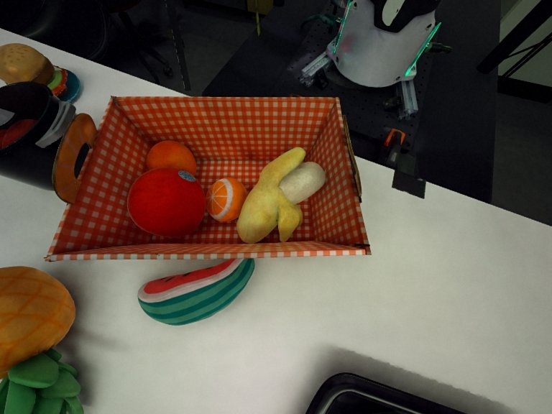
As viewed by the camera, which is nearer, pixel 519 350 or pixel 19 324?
pixel 19 324

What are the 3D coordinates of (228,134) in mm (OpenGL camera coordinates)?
(-64, 96, -252)

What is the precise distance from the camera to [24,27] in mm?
948

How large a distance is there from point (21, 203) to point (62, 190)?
216 mm

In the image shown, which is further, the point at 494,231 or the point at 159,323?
the point at 494,231

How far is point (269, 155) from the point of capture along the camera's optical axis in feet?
0.94

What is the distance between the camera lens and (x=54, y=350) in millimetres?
188

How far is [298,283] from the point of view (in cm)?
24.1

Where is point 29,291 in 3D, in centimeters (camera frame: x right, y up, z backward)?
(-23.3, -8.0, -17.9)

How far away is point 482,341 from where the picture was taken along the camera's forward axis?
0.737 feet

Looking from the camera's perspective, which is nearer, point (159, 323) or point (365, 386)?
point (365, 386)

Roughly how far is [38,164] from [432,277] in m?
0.50

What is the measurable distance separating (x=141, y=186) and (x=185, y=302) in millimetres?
123

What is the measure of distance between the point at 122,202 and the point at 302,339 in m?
0.26

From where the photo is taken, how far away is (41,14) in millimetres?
969

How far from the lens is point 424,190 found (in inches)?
11.58

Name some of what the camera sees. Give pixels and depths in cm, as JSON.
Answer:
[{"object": "red plush toy", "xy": [174, 199], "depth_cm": 18.9}, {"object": "orange toy", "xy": [223, 200], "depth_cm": 22.0}, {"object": "watermelon slice toy", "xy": [222, 283], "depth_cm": 19.4}, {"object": "banana toy", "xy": [283, 173], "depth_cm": 20.0}]

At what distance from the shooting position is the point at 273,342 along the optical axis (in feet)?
0.71
